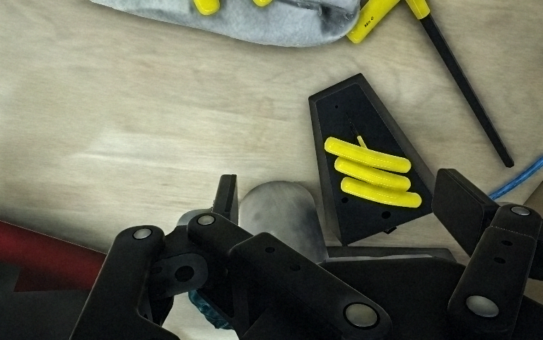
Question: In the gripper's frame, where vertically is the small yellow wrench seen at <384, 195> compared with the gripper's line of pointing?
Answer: down: 0.073 meters

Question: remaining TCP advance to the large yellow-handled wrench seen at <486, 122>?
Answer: 0.234 meters

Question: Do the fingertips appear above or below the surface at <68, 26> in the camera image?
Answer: below

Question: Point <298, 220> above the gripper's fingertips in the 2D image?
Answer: no

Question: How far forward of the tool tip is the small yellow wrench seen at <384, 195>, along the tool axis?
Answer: 0.119 meters

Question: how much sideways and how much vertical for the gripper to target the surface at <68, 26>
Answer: left: 0.205 meters, then up: 0.060 meters

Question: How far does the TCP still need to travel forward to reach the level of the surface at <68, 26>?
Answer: 0.208 meters

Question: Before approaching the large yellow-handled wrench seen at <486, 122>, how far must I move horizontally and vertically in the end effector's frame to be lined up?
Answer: right: 0.227 meters, then down: 0.042 meters

